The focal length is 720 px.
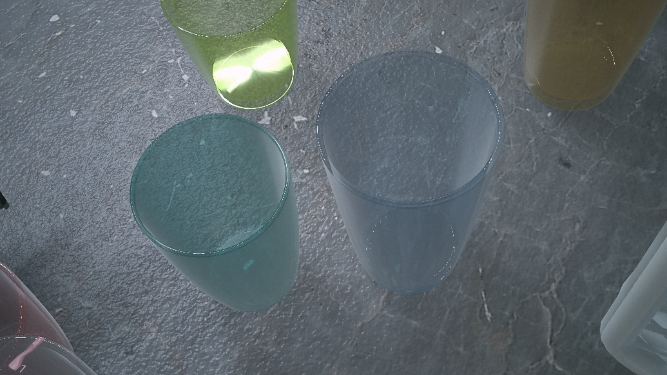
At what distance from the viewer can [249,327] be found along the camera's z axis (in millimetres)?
431

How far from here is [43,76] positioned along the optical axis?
21.29 inches

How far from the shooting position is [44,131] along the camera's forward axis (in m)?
0.52

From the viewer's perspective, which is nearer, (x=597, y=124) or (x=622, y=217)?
(x=622, y=217)

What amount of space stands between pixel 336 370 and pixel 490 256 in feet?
0.38

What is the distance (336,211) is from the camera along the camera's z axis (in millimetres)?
464

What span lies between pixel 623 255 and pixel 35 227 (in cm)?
37.7

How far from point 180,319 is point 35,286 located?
0.334ft

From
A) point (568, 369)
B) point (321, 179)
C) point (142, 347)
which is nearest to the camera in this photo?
point (568, 369)

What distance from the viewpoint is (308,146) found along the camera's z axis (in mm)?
489

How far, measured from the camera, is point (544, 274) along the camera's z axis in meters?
0.43

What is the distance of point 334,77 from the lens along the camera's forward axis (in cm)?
51.5

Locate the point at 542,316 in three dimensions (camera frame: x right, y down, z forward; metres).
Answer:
(0.122, 0.075, 0.418)

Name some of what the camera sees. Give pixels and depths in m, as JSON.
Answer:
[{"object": "tall blue glass", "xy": [401, 203], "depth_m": 0.305}, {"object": "green glass", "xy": [232, 40], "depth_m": 0.424}, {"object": "teal glass", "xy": [233, 165], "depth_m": 0.405}]

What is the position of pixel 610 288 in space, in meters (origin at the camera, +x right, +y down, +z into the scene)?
(0.162, 0.059, 0.422)

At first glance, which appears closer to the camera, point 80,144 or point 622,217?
point 622,217

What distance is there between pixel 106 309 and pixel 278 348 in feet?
0.37

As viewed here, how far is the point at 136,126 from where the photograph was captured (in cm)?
51.0
